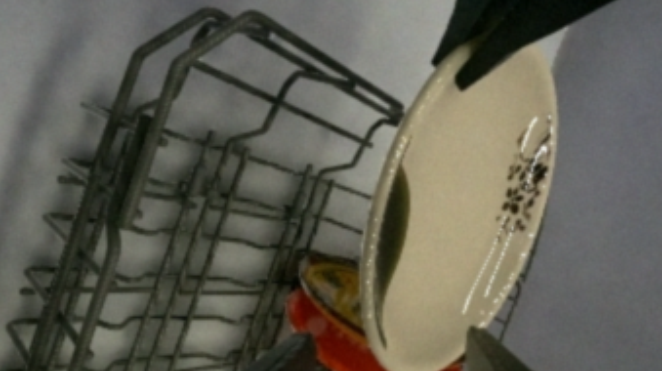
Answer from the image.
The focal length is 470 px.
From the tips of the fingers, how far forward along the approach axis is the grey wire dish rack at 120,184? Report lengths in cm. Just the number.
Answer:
6.0
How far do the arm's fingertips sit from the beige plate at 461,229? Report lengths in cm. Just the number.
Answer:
9.7
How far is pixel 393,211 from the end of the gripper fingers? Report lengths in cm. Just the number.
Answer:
5.0
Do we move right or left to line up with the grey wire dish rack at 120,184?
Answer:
left
